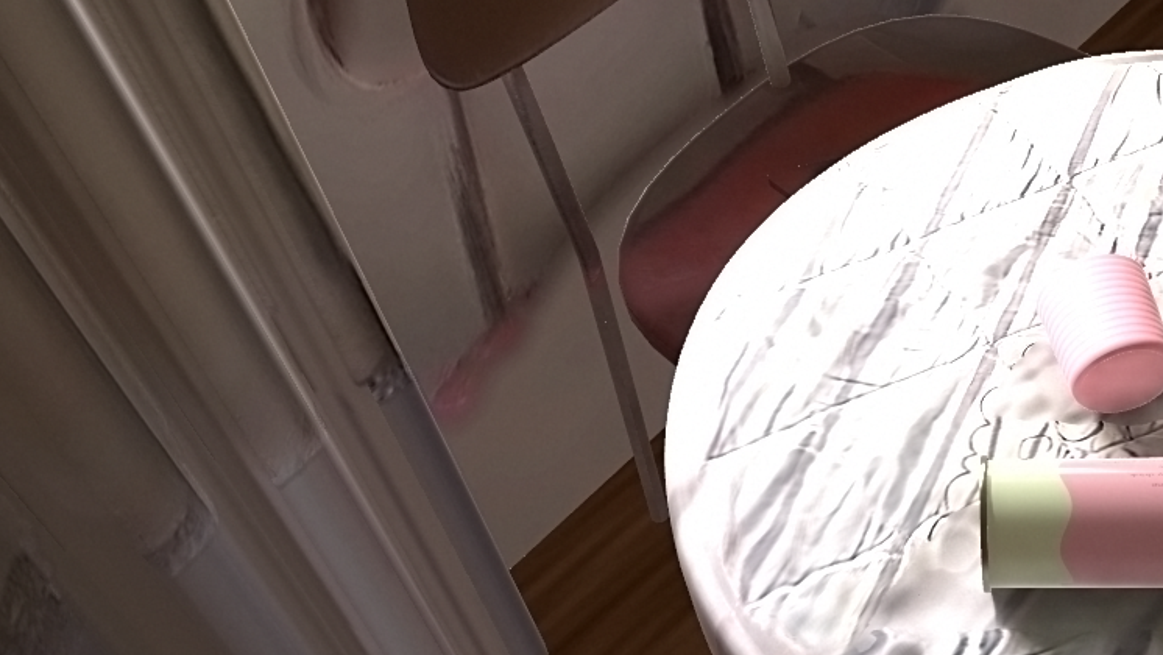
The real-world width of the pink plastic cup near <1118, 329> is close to 5.8 centimeters.
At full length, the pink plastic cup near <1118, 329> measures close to 8.5 centimeters.
